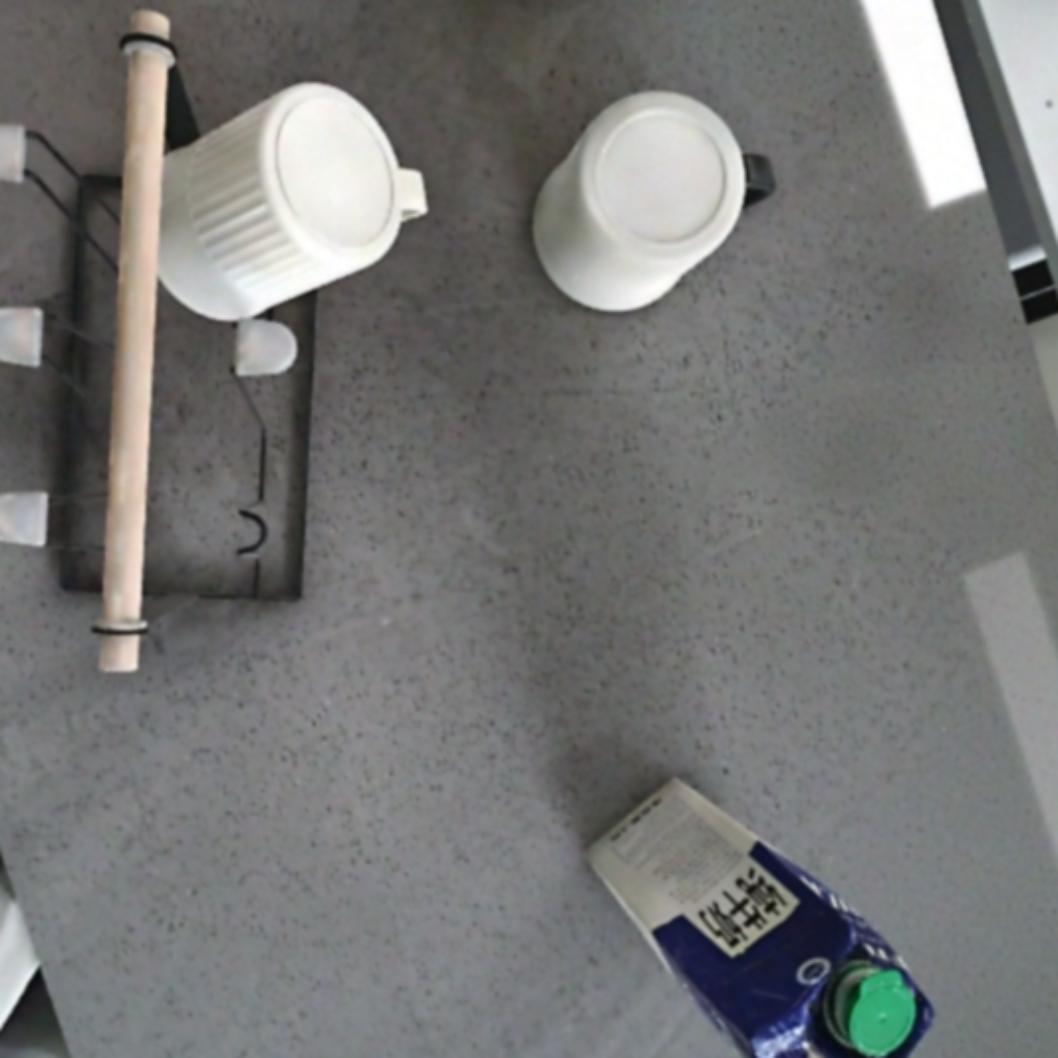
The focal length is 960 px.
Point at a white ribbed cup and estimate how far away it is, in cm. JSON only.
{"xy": [219, 253], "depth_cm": 41.3}
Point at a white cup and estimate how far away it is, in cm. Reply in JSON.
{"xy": [614, 205], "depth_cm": 47.2}
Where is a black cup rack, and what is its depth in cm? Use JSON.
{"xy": [2, 338], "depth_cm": 37.1}
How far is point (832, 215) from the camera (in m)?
0.568
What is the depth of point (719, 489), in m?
0.564
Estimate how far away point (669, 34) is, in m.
0.558
